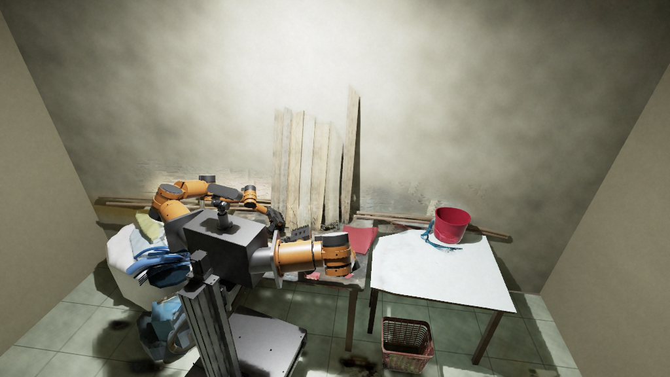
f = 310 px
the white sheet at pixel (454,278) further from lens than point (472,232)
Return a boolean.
False

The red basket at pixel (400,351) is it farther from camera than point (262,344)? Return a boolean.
True

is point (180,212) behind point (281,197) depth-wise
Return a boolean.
False

